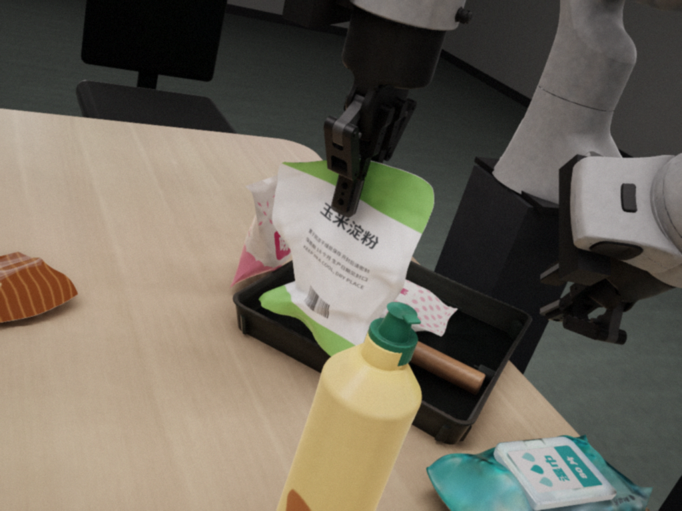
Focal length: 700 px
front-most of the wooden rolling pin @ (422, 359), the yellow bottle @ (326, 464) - The yellow bottle.
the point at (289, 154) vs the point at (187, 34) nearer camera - The point at (289, 154).
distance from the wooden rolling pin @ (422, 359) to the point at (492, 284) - 29.9 cm.
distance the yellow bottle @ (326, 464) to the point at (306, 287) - 27.4 cm.
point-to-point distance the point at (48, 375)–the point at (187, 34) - 180.5 cm.
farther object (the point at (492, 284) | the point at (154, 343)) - The point at (492, 284).
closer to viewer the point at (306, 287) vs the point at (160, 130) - The point at (306, 287).
